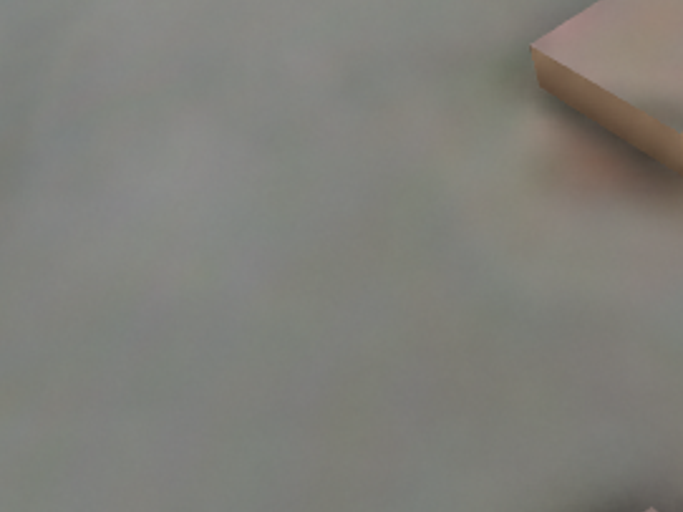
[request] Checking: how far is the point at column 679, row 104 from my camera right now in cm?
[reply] Approximately 12.3 centimetres.
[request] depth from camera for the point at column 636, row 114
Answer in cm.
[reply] Approximately 12.7 centimetres.
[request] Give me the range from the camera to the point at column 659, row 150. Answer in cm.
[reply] Approximately 12.9 centimetres.
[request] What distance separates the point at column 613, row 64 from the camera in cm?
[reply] Approximately 13.2 centimetres.
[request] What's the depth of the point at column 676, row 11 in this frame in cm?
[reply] Approximately 13.3 centimetres.
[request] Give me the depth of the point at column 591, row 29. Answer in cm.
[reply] Approximately 13.8 centimetres.
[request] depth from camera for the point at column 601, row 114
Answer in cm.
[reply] Approximately 13.7 centimetres.
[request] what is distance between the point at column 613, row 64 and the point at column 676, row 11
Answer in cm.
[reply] Approximately 1.6 centimetres.
